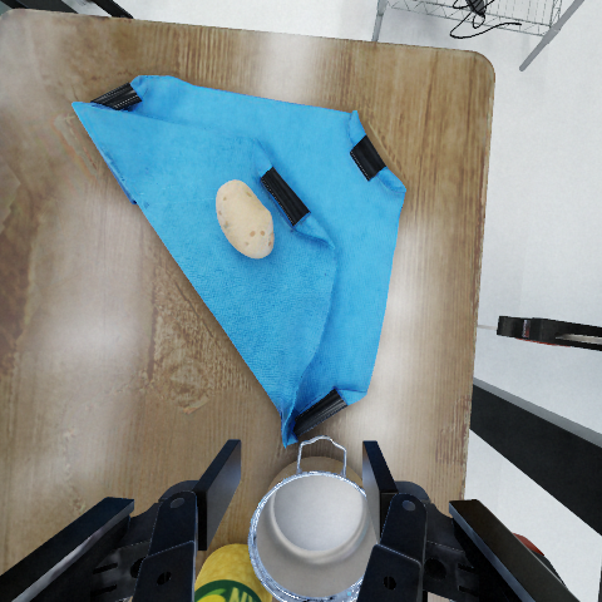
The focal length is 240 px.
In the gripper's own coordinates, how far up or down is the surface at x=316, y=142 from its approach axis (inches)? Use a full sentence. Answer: In the end effector's frame, the vertical correction needed to align with the surface at x=316, y=142 is 8.8 in up.
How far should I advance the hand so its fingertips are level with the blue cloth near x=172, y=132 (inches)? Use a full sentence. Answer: Moving straight along its axis, the tool tip reaches the level of the blue cloth near x=172, y=132 after 2.7 in.
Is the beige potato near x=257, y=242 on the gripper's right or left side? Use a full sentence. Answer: To grasp the beige potato near x=257, y=242, the jaws have to slide left.
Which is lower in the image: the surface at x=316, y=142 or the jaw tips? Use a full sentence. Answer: In the image, the jaw tips appear lower than the surface at x=316, y=142.
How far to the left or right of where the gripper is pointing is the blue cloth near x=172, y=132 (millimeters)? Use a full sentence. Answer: The lateral offset of the blue cloth near x=172, y=132 from the gripper fingertips is 117 mm to the left.
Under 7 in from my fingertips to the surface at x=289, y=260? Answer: Yes
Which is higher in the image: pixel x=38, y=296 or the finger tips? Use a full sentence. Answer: In the image, pixel x=38, y=296 appears higher than the finger tips.
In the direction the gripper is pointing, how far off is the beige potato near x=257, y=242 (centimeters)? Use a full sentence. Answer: Ignoring sideways offset, the beige potato near x=257, y=242 is ahead of the fingertips along the gripper's axis by 4.1 cm.
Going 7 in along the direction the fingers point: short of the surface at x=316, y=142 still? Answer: No
